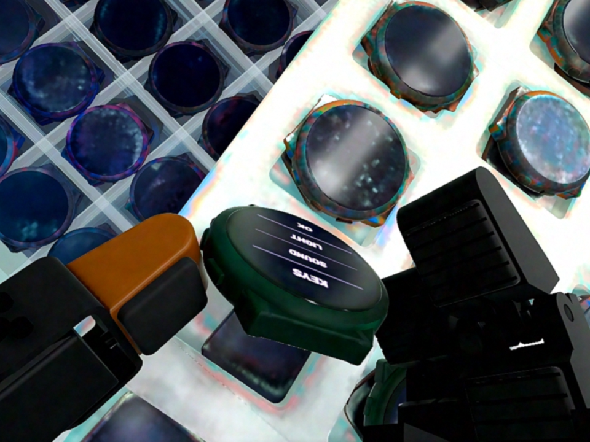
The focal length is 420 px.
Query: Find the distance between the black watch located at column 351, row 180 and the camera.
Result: I'd say 18 centimetres.
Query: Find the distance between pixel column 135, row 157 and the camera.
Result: I'd say 29 centimetres.
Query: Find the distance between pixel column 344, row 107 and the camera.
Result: I'd say 18 centimetres.
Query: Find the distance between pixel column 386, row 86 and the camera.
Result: I'd say 20 centimetres.
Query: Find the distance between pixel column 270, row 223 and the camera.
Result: I'd say 12 centimetres.
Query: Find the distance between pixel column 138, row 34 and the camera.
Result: I'd say 30 centimetres.
